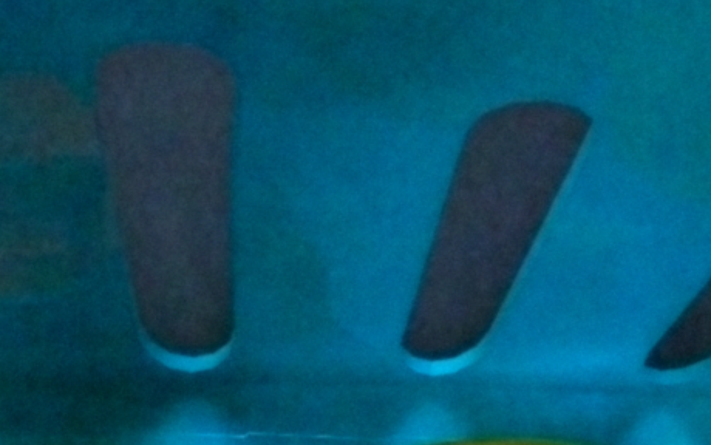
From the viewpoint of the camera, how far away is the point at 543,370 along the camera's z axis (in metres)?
0.187

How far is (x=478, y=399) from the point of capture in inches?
7.58

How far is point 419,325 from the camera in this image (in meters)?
0.200

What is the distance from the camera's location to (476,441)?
152mm

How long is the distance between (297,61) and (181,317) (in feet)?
0.262

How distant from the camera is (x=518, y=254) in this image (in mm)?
204

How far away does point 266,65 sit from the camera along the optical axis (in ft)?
0.407

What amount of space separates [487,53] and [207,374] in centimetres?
7.8

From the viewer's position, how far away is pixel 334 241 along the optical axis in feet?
0.504

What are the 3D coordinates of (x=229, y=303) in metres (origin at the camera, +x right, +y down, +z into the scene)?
(-0.017, 0.011, 0.198)

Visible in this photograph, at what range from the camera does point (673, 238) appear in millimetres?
153

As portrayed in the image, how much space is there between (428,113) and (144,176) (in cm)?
7.8

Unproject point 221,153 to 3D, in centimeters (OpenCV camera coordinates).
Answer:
(-1.8, -0.9, 20.3)

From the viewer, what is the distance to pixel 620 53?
0.123m

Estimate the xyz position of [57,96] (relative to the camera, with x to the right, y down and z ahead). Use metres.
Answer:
(-0.025, -0.010, 0.127)
